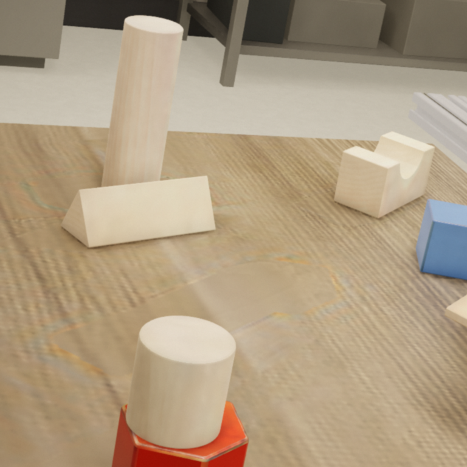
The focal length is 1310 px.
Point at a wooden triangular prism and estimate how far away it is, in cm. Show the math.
Location: (110, 227)
Opposite edges: (62, 221), (210, 201)
Span in pixels = √((210 − 62)² + (221 − 201)²) = 149 px
Actual span ≈ 7.6 cm
Distance = focal length × actual span ÷ span in pixels = 1310 × 7.6 ÷ 149 = 66.8 cm
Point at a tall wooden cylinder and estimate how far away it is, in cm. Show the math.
Location: (151, 70)
Opposite edges: (113, 99), (171, 107)
Span in pixels = √((171 − 113)² + (107 − 99)²) = 59 px
Actual span ≈ 2.9 cm
Distance = focal length × actual span ÷ span in pixels = 1310 × 2.9 ÷ 59 = 64.4 cm
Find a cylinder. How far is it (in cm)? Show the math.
Location: (161, 416)
Opposite edges: (169, 448), (191, 316)
Span in pixels = √((191 − 169)² + (448 − 316)²) = 134 px
Actual span ≈ 4.1 cm
Distance = focal length × actual span ÷ span in pixels = 1310 × 4.1 ÷ 134 = 40.1 cm
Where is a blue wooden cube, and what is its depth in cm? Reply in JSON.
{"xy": [451, 224], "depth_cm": 64.6}
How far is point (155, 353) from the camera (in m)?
0.380
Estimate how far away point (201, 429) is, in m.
0.390
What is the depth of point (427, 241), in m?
0.650
